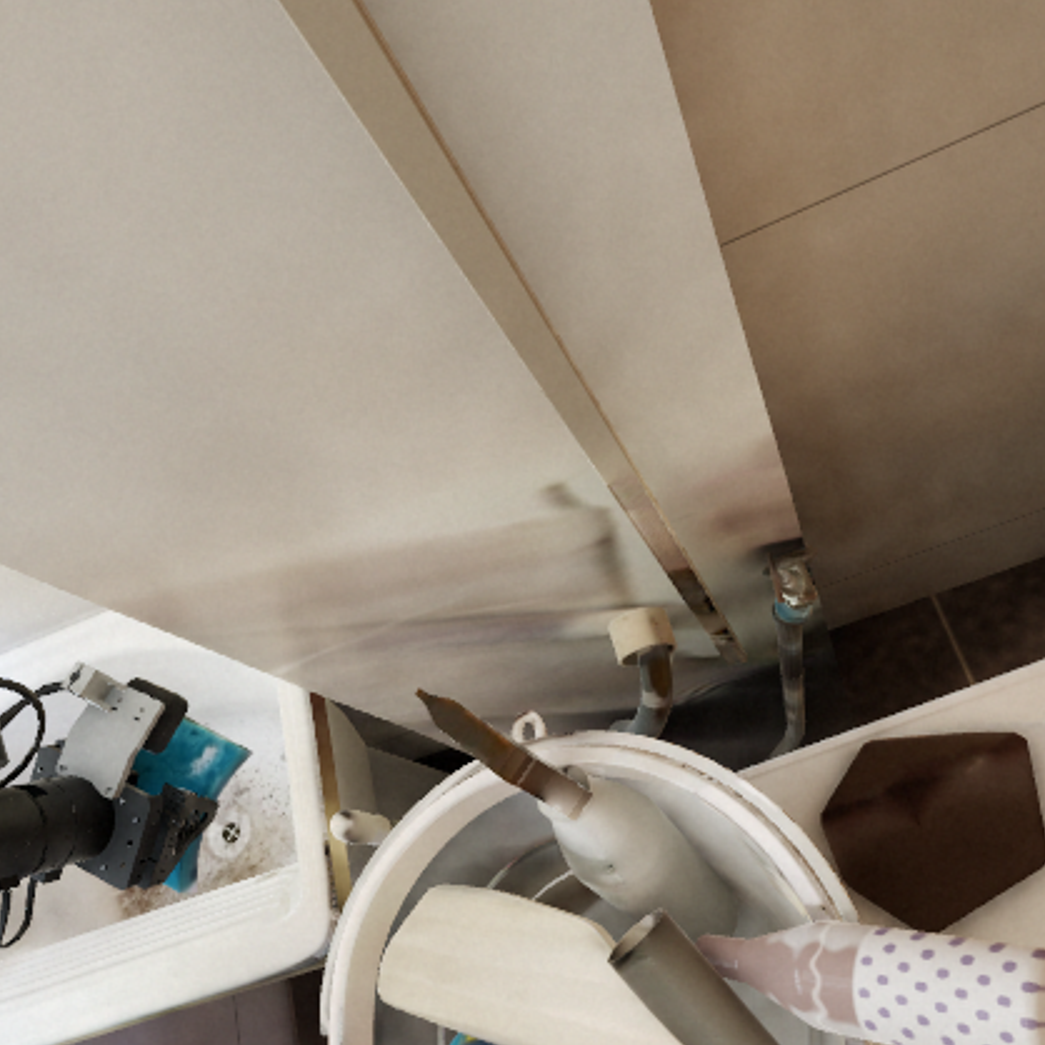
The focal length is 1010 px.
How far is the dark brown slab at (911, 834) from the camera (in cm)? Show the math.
Actual span ≈ 14.3 cm
Endpoints: (830, 851), (1039, 809)
Span in pixels = √((1039 − 830)² + (851 − 809)²) = 213 px
Depth = focal length × actual span / span in pixels = 1010 × 14.3 / 213 = 67.8 cm
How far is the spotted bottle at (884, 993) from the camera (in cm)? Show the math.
Actual span ≈ 5.2 cm
Endpoints: (874, 1042), (898, 930)
Span in pixels = √((898 − 874)² + (1042 − 930)²) = 115 px
Depth = focal length × actual span / span in pixels = 1010 × 5.2 / 115 = 45.7 cm
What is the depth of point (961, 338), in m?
0.93
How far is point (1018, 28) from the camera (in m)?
0.62
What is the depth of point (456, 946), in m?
0.58
